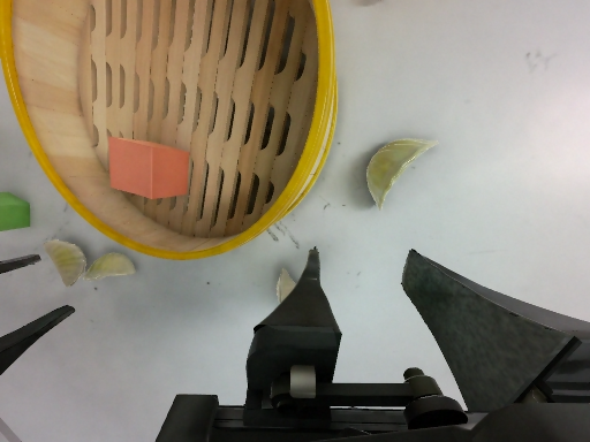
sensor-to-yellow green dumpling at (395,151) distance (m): 0.132
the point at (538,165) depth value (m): 0.135
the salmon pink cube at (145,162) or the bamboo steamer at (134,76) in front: salmon pink cube
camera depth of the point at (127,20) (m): 0.143
